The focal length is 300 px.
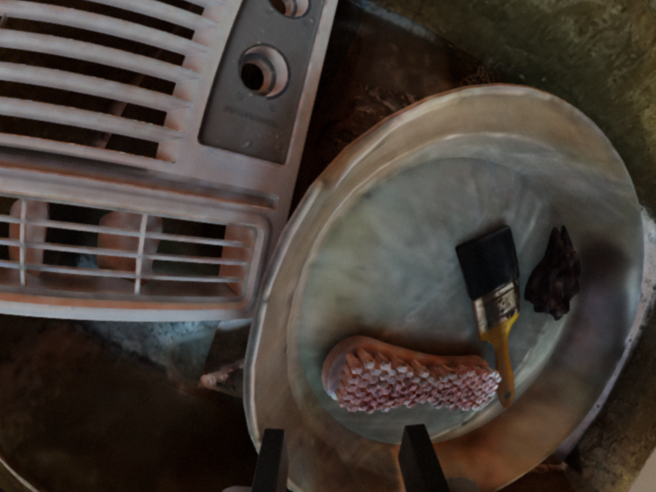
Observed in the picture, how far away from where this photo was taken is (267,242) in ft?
0.58

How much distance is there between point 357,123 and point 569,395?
384 mm

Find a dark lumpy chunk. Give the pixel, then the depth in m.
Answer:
[551,299], 0.223 m

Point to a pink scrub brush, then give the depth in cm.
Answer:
(369, 382), 20.7 cm

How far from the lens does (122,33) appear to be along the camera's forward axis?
0.09 meters

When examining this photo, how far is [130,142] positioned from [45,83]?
0.14 m

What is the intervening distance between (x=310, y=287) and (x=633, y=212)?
0.31m

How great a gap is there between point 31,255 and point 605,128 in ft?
1.67

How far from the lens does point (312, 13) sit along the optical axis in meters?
0.16

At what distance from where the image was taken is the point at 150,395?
0.720 ft

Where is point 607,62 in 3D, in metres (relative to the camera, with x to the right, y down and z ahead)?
(0.265, -0.172, 0.158)

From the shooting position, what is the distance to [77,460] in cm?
13.2

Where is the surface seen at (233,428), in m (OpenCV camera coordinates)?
(-0.087, 0.169, 0.235)

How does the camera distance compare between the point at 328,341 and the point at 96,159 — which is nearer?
the point at 96,159

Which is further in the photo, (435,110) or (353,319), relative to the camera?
(353,319)

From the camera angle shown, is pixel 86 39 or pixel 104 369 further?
pixel 104 369

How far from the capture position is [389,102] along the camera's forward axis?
0.24 metres

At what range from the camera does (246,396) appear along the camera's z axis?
148 millimetres

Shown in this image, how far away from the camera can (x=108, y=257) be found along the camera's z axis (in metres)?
0.15

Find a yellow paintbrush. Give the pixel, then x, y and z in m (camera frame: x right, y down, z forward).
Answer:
[496, 250], at (0.141, 0.004, 0.227)
